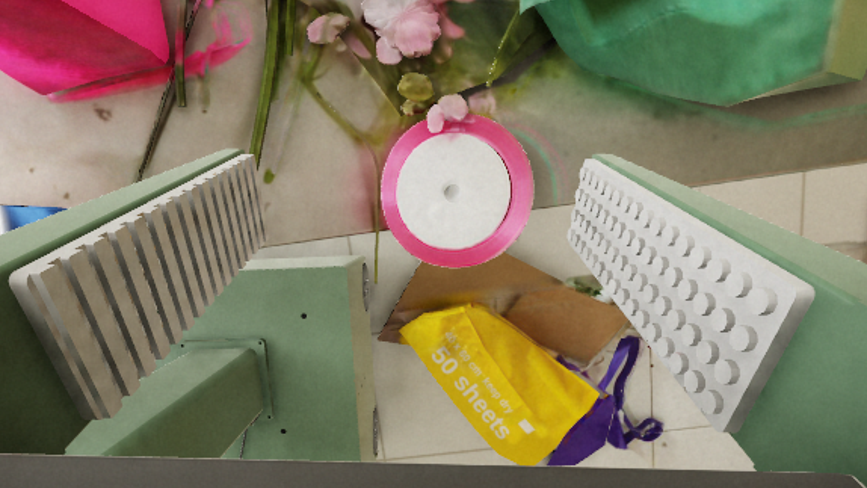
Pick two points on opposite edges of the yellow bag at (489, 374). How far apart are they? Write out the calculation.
True span ≈ 25.6 cm
Opposite edges: (459, 409), (523, 337)
Apparent span = √((523 − 459)² + (409 − 337)²) = 96 px
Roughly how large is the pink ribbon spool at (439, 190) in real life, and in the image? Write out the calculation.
True span ≈ 7.9 cm
Opposite edges: (381, 190), (532, 190)
Apparent span = 532 − 381 = 151 px
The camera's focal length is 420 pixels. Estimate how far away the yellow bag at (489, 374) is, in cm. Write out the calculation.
Distance from the camera = focal length × true span ÷ apparent span = 420 × 25.6 ÷ 96 = 112.0 cm
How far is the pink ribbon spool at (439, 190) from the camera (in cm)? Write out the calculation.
Distance from the camera = focal length × true span ÷ apparent span = 420 × 7.9 ÷ 151 = 22.0 cm
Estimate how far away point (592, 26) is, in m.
0.19
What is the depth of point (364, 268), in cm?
107.4
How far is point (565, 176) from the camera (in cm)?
23.6
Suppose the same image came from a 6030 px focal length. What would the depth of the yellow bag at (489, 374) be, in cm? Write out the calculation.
Distance from the camera = focal length × true span ÷ apparent span = 6030 × 25.6 ÷ 96 = 1608.0 cm
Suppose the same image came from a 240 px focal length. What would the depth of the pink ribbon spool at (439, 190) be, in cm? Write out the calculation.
Distance from the camera = focal length × true span ÷ apparent span = 240 × 7.9 ÷ 151 = 12.6 cm
